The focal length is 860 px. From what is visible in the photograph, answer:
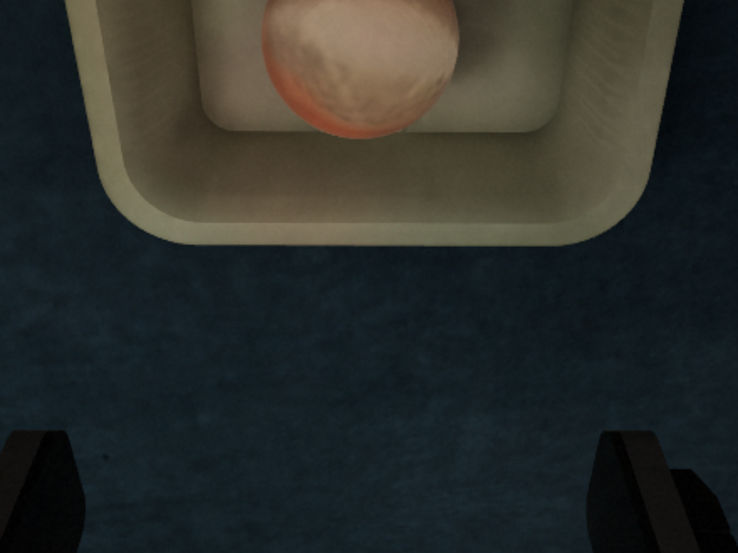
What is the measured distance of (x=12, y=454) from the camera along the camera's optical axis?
0.12 m

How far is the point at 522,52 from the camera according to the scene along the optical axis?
31.5 cm

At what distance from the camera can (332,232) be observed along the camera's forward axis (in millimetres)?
310

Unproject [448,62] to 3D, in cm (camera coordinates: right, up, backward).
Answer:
(2.5, 6.7, -26.6)

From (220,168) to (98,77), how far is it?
0.06 meters

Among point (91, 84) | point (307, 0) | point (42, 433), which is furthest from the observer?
point (91, 84)

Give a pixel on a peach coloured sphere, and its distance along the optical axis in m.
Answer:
[384,25], 0.247 m

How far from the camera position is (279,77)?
26.5 cm

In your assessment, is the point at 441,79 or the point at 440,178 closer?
the point at 441,79

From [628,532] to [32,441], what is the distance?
3.29 inches

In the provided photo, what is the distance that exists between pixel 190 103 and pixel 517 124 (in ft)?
0.41

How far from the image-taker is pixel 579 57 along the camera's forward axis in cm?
30.4

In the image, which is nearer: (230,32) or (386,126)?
(386,126)

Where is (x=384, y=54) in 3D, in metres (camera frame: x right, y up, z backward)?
(0.005, 0.065, -0.250)

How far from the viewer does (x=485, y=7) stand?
304 millimetres

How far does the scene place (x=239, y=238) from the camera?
0.31m

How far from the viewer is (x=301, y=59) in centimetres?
25.4

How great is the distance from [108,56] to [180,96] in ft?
0.14
